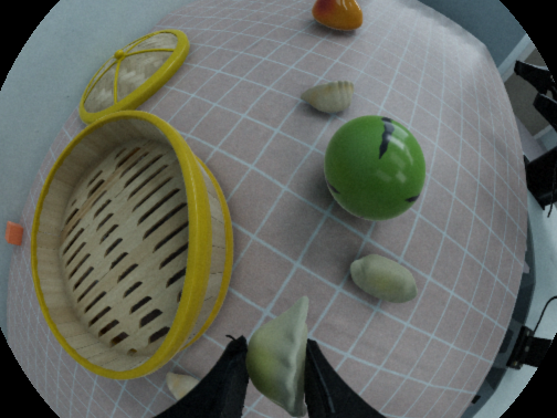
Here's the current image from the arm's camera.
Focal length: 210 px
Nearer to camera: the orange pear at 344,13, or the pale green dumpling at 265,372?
pale green dumpling
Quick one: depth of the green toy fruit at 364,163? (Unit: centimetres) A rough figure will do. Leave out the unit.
11
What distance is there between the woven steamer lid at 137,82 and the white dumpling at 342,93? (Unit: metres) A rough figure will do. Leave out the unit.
0.25
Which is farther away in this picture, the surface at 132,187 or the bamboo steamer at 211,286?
surface at 132,187
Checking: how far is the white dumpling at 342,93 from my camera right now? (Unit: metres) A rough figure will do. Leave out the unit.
0.17
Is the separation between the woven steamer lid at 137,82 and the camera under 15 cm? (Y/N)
N.
